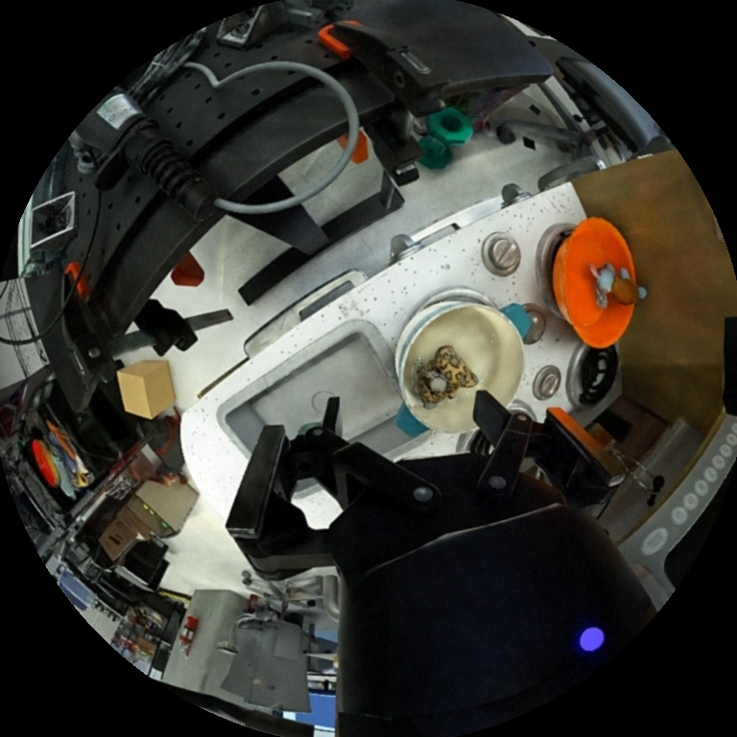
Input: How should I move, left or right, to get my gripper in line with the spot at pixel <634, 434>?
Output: right
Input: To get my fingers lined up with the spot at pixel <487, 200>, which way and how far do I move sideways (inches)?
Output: Around 7.3 in to the right.
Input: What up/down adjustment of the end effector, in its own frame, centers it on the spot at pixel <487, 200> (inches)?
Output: The up/down offset of the spot at pixel <487, 200> from the tool axis, in the gripper frame, is 9.1 in up.
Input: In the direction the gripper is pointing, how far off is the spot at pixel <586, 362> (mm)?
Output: 108 mm along the approach axis.
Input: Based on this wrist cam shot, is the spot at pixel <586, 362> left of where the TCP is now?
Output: No.
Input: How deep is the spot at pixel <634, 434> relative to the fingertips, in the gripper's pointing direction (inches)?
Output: The spot at pixel <634, 434>: 1.5 in.
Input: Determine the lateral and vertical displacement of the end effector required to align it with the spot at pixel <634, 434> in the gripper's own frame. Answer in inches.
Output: Move the gripper 16.1 in to the right and 4.3 in down.
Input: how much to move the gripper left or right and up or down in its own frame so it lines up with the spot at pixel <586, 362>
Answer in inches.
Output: The alignment correction needed for the spot at pixel <586, 362> in the gripper's frame is 11.6 in to the right and 0.4 in down.
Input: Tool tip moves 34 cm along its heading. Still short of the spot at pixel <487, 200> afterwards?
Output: No.
